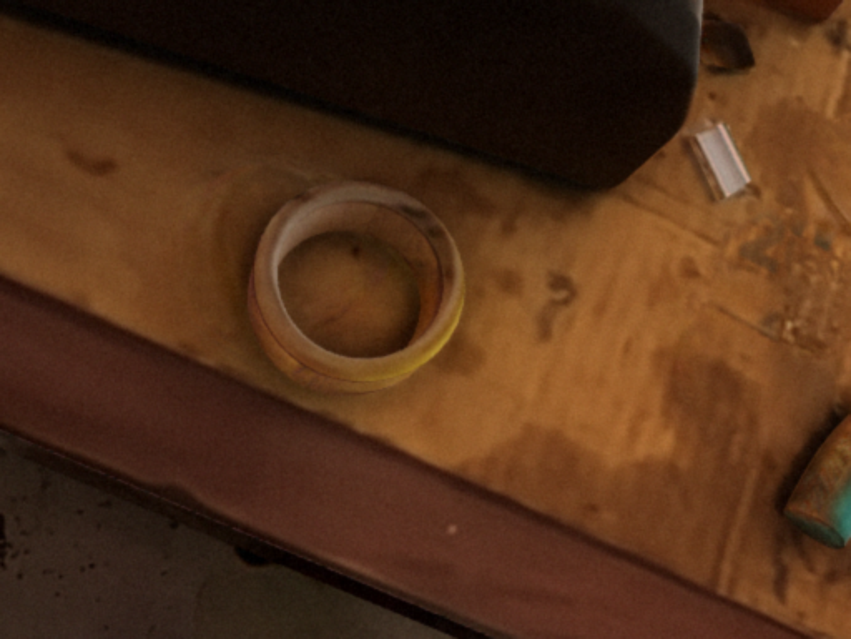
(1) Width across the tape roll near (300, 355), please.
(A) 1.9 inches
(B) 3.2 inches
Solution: (A) 1.9 inches
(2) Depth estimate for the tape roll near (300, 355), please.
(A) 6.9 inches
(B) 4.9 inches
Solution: (A) 6.9 inches
